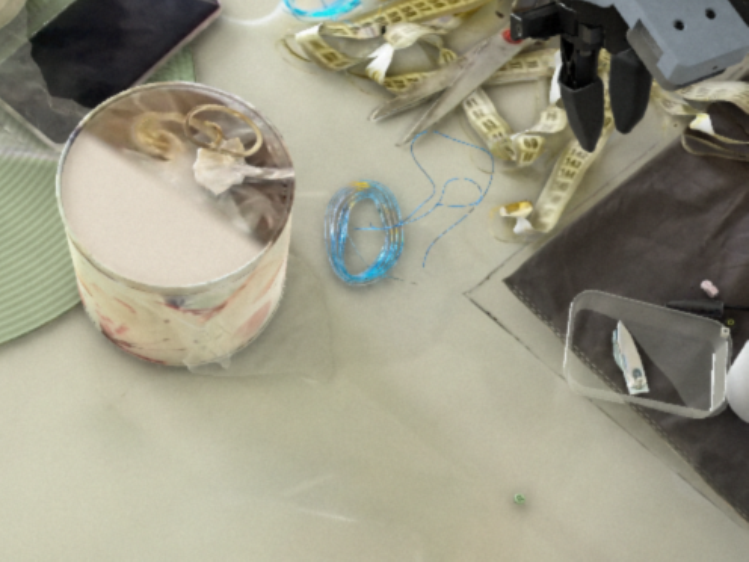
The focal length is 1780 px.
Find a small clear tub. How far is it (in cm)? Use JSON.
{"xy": [678, 352], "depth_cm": 108.6}
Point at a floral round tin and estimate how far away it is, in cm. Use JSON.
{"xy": [183, 231], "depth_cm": 99.2}
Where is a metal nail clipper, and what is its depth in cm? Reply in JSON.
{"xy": [628, 349], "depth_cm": 106.4}
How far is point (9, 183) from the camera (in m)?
1.127
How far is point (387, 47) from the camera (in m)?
1.173
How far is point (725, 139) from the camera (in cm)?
112.5
